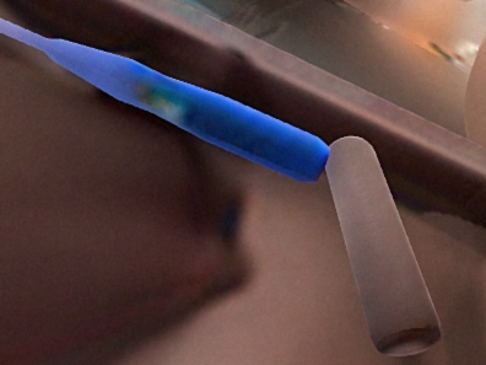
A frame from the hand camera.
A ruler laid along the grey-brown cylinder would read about 5 in.
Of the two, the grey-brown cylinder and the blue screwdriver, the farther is the blue screwdriver.
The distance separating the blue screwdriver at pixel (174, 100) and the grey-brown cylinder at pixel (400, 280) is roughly 6 in.
